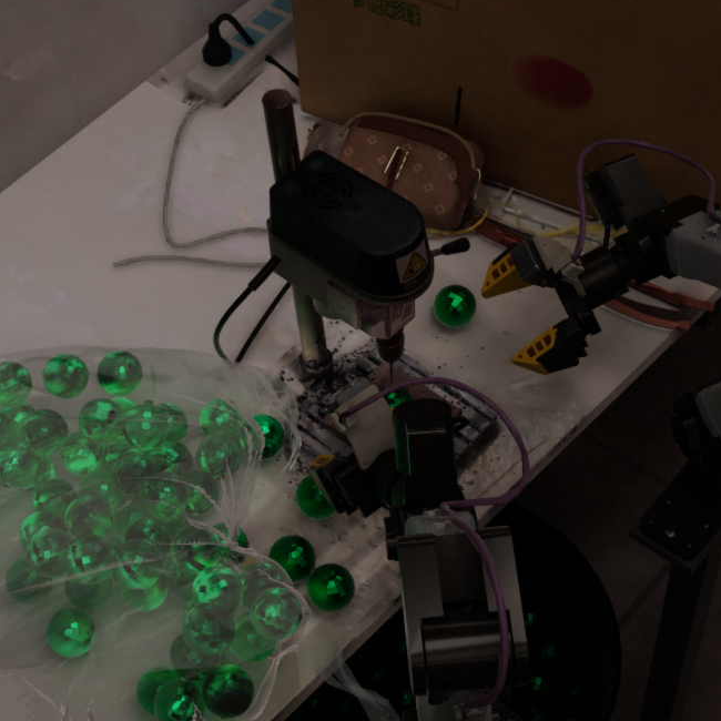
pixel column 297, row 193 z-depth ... 1.6 meters.
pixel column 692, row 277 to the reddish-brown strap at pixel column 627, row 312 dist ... 0.4 meters.
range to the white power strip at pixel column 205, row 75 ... 2.2 meters.
